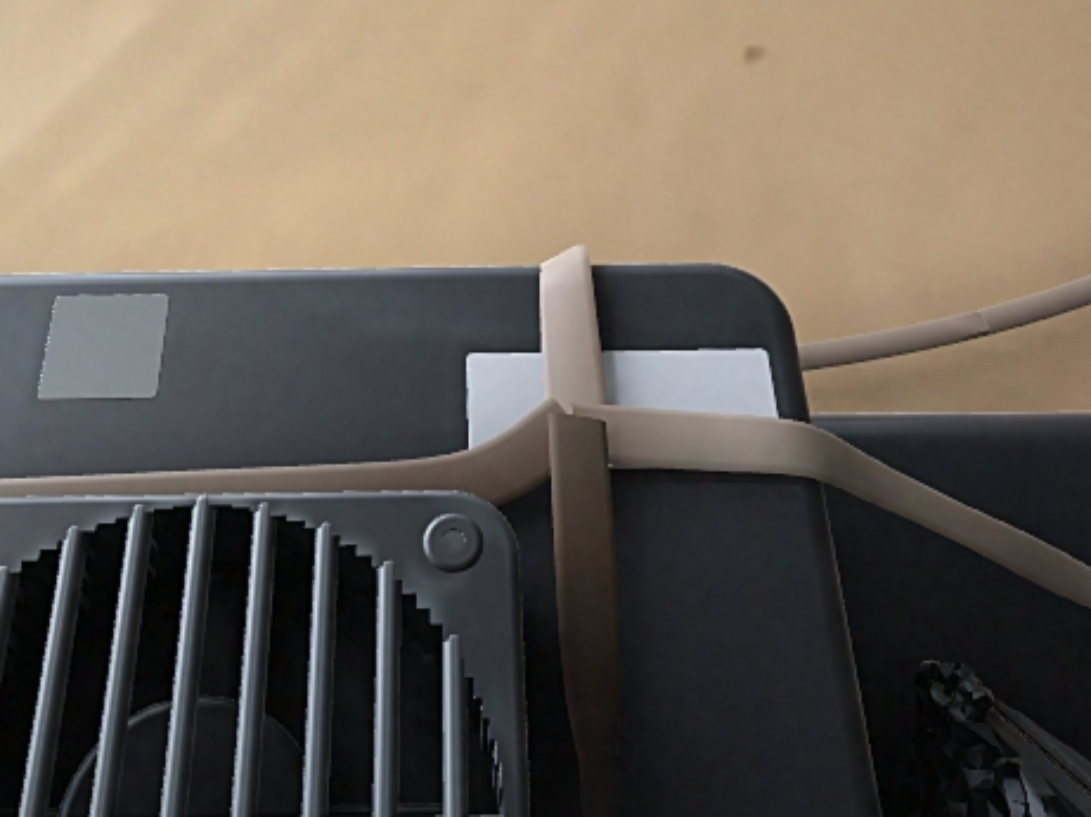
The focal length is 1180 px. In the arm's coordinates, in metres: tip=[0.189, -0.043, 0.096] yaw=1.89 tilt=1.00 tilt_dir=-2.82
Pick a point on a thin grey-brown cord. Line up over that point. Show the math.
Thin grey-brown cord: pixel (962, 332)
Where the gripper would land: (374, 744)
Offset right in the picture ≈ 0.076 m
Offset up in the picture ≈ 0.057 m
Picture right, in the arm's axes = (cos(yaw), sin(yaw)) = (cos(1.89), sin(1.89)) = (-0.314, 0.949)
Picture up, in the arm's axes = (-sin(yaw), cos(yaw)) = (-0.949, -0.314)
Move = offset right × picture right + offset up × picture up = 0.076 × (-0.314, 0.949) + 0.057 × (-0.949, -0.314) = (-0.078, 0.054) m
Target = tip + move = (0.189, -0.043) + (-0.078, 0.054) = (0.111, 0.011) m
Length of the move = √((-0.078)² + 0.054²) = 0.095 m
Lined up to begin with (within 0.02 m)? 0.095 ≥ 0.02, so no
